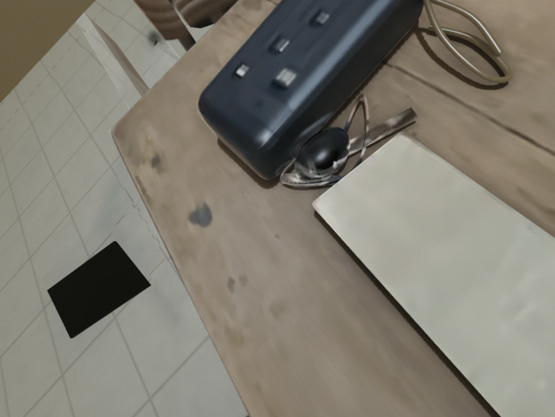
Question: Can you see whether the dark rectangular box located at (273,107) or the white board located at (449,281) is farther from the camera? Reply in plain English.
Answer: My answer is the dark rectangular box.

Question: I need to know which of point (450,224) and point (224,93) is farther from the camera. Reply in plain English.
Answer: That would be point (224,93).

Question: So how far away from us is point (519,230) in this picture (cm)? Reply in plain English.
Answer: About 8.1 centimetres.

Question: Which sits in front relative to the camera, point (504,370) or point (321,127)? Reply in plain English.
Answer: Point (504,370).

Question: Looking at this photo, what's the depth of point (440,336) (cm)? Reply in plain English.
Answer: I'd estimate 8.0 centimetres.

